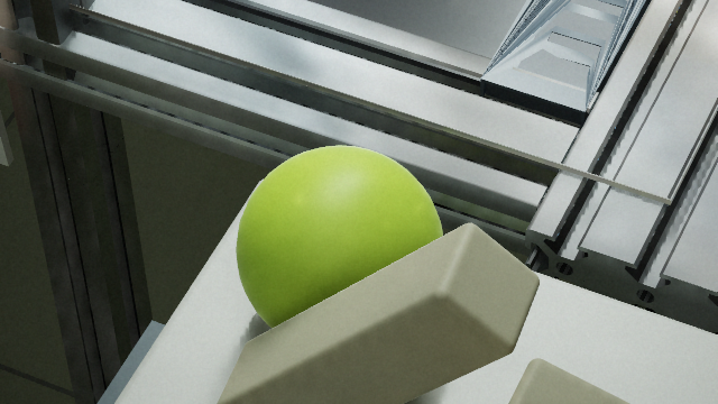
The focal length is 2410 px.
From the viewpoint of this photo, the beige rectangular blocks at (x=401, y=357) is 70.5 centimeters away.
The depth of point (x=44, y=165) exceeds that of point (x=298, y=313) by 20.0 centimeters.
Seen from the camera, point (x=14, y=28) lies at a depth of 90.2 centimeters.
Along the camera's viewing axis, point (x=204, y=101) is 88.0 centimeters out.
